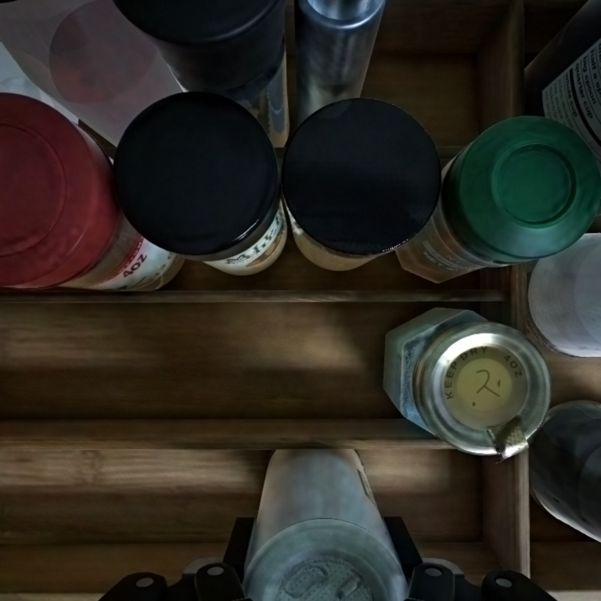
1. Point x=268, y=556 — depth, in centimetres? Roughly is fine.
14 cm
2. what depth is point x=205, y=111 at
(in centimetres) Roughly is fine.
15 cm
3. Which is further off, point x=512, y=422 or point x=143, y=422?
point x=143, y=422
4. What's the range from the camera to point x=220, y=515, in centimetres? Roughly is fine.
25 cm
5. Measure how far point x=205, y=111 and point x=80, y=476 are from each other. (in centimetres) Roughly is fine.
20 cm
6. Give me the depth of point x=80, y=476. (in centimetres) Roughly is fine.
26 cm
7. From the camera, how far is point x=434, y=108, in centimetres? Roughly is fine.
26 cm
8. For the log: distance between point x=512, y=422 and point x=268, y=556, in centimetres? Roughly is fine.
10 cm
